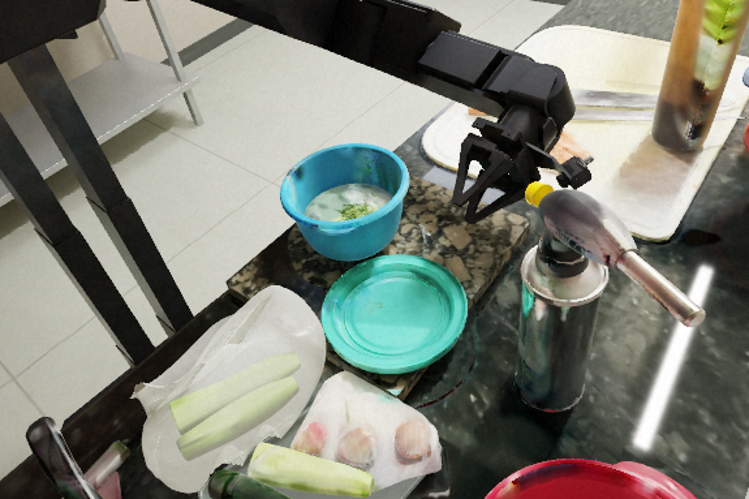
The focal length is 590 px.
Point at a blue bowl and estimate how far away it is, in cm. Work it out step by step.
Position in the image: (321, 167)
Endpoints: (281, 201), (402, 201)
Apparent size = 402 − 281 = 121 px
Real size ≈ 15.5 cm
Depth = focal length × real size / apparent size = 590 × 15.5 / 121 = 75.6 cm
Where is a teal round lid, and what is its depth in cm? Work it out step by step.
Position in the image: (408, 310)
Endpoints: (322, 313), (467, 313)
Apparent size = 467 − 322 = 145 px
Real size ≈ 17.3 cm
Depth = focal length × real size / apparent size = 590 × 17.3 / 145 = 70.4 cm
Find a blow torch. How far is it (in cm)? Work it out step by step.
Position in the image: (569, 312)
Endpoints: (520, 324), (592, 340)
Apparent size = √((592 − 520)² + (340 − 324)²) = 74 px
Real size ≈ 6.7 cm
Depth = focal length × real size / apparent size = 590 × 6.7 / 74 = 53.4 cm
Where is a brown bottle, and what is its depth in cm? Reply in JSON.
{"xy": [684, 91], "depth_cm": 82.5}
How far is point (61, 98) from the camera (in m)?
0.843
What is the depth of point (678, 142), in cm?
87.8
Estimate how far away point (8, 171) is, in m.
0.828
